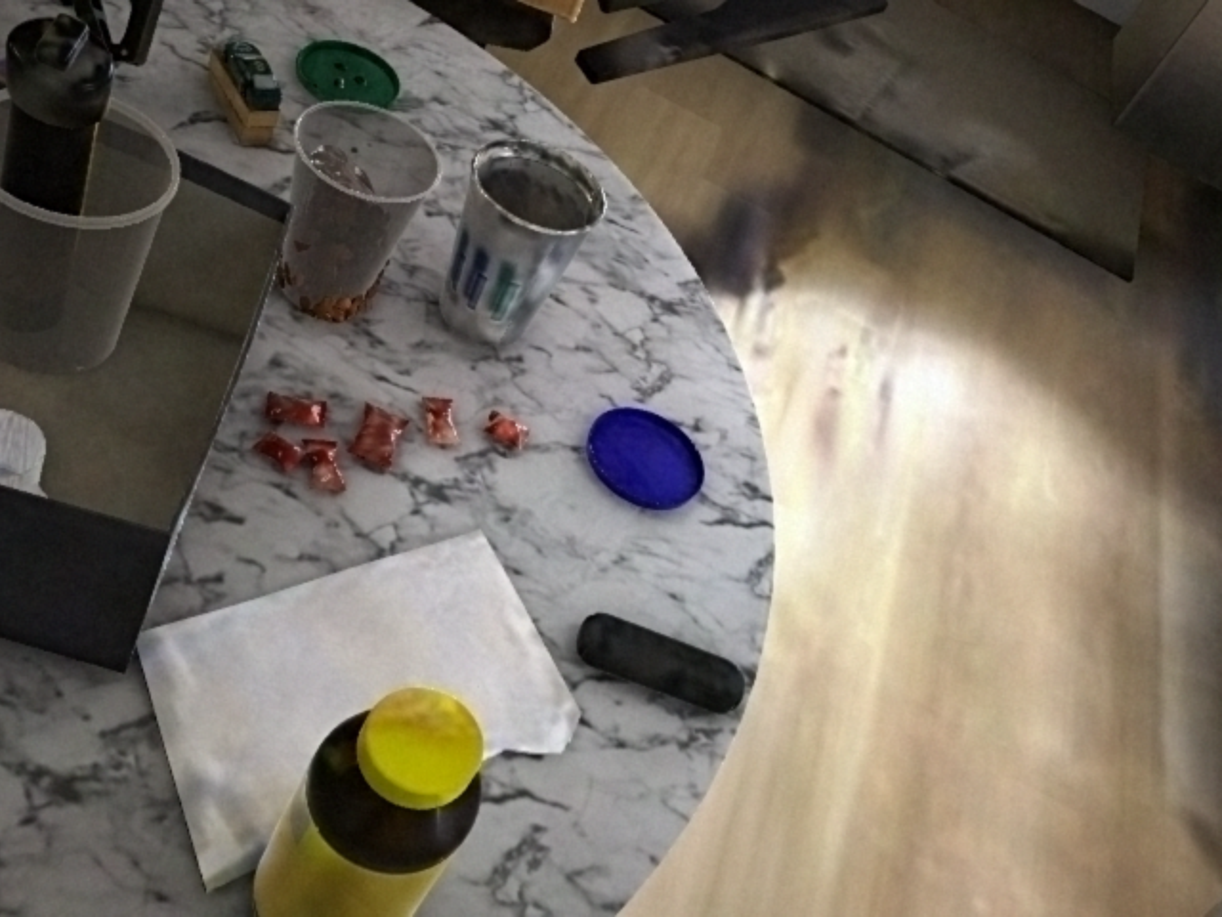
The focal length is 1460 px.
Does the steel tumbler measure wider than 40 mm across?
yes

How wide does the black rounded slab measure? [mm]
35

How far away from the viewer does the black rounded slab sit? [mm]
888

From end to end, how long is the black rounded slab? [mm]
110

